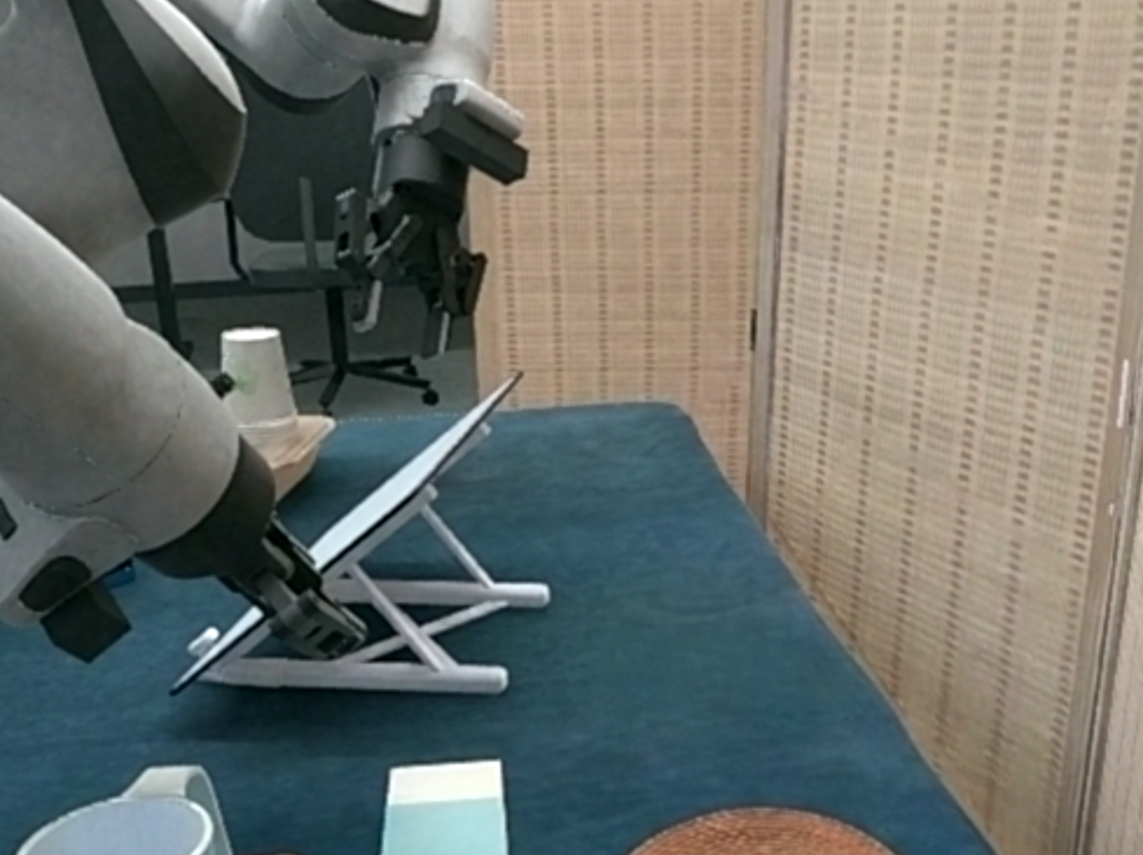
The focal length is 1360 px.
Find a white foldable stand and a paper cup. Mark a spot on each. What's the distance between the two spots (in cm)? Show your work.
White foldable stand: pixel (309, 676), depth ≈ 91.3 cm
Paper cup: pixel (260, 398), depth ≈ 126.7 cm
Gap in the image plane ≈ 25.9 cm
Depth gap = 126.7 − 91.3 = 35.4 cm
Distance = √(gap in the image plane² + depth gap²) = √(25.9² + 35.4²) = 43.9 cm
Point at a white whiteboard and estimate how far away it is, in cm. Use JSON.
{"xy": [419, 484], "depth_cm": 80.1}
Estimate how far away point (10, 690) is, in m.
0.93
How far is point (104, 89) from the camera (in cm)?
53.0
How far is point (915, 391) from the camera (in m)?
1.20
